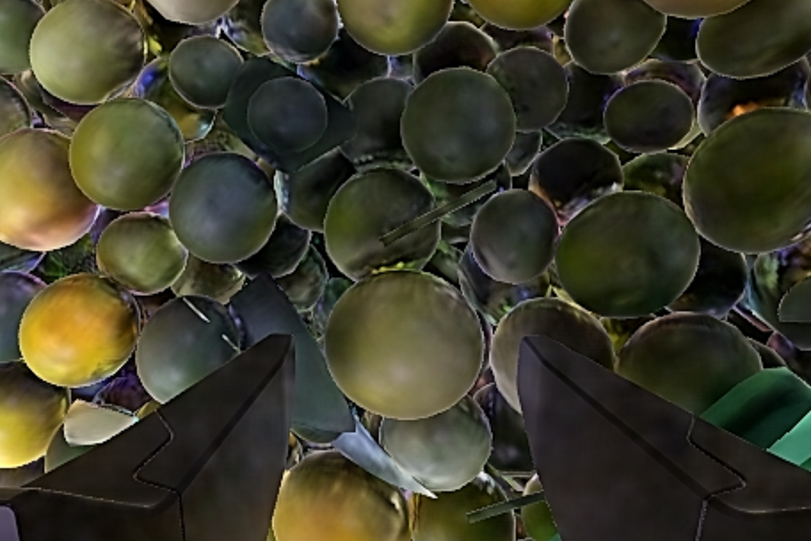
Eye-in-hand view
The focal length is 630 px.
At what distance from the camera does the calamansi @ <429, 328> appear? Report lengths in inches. 4.0 inches
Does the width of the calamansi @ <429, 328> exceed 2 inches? no
